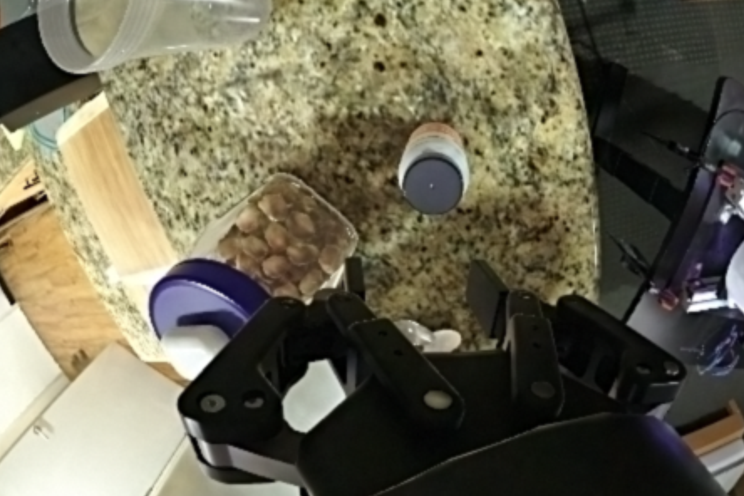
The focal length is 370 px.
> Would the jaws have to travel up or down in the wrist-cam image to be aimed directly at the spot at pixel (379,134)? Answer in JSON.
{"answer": "up"}
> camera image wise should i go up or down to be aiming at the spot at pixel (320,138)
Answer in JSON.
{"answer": "up"}
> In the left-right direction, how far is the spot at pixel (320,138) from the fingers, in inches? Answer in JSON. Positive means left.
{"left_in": 2.3}
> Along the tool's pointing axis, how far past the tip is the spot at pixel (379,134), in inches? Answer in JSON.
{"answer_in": 7.1}
